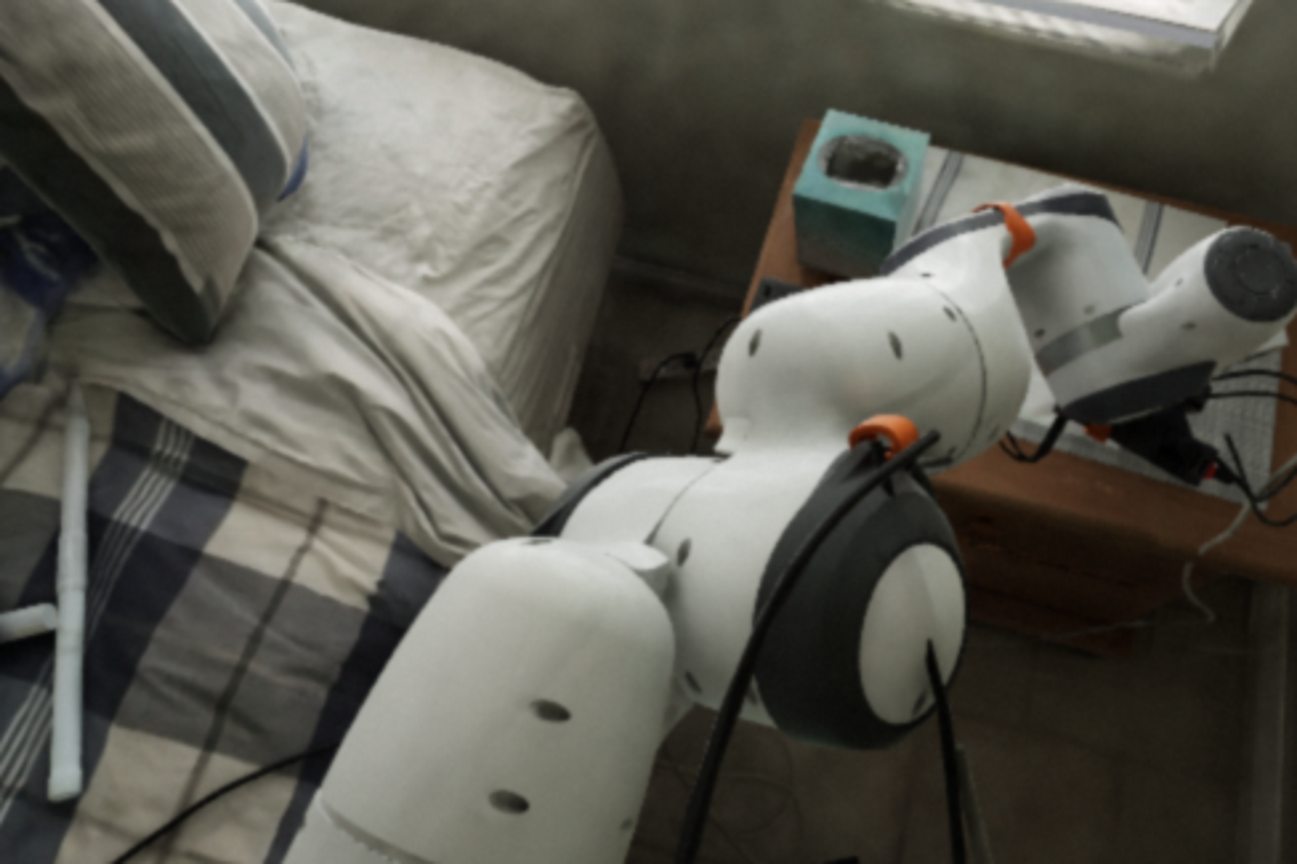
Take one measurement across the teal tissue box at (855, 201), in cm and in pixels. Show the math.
Actual size ≈ 16.9 cm
Endpoints: (837, 276), (876, 120)
Apparent size = √((876 − 837)² + (276 − 120)²) = 161 px
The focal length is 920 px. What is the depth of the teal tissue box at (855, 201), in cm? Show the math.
Distance from the camera = focal length × actual size ÷ apparent size = 920 × 16.9 ÷ 161 = 96.6 cm
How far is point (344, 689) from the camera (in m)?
0.843
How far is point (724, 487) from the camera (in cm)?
38.8
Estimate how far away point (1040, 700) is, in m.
1.431
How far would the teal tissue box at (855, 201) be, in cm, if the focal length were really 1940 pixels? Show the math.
Distance from the camera = focal length × actual size ÷ apparent size = 1940 × 16.9 ÷ 161 = 203.6 cm
